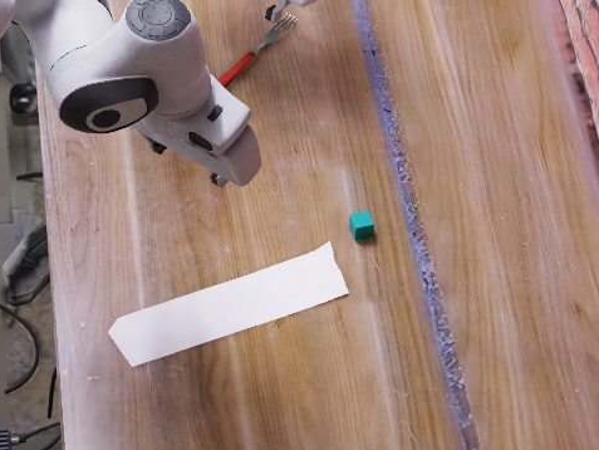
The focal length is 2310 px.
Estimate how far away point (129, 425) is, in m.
2.783
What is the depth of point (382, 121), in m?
3.128
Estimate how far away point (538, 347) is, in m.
2.869
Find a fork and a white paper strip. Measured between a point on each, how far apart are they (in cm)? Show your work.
Fork: pixel (246, 60), depth: about 318.9 cm
White paper strip: pixel (310, 284), depth: about 293.0 cm
Gap across the image: about 31.1 cm
Depth gap = 318.9 - 293.0 = 25.9 cm
Distance = sqrt(gap across the image^2 + depth gap^2) = sqrt(31.1^2 + 25.9^2) = 40.5 cm
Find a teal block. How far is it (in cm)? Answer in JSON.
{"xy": [366, 228], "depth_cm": 296.9}
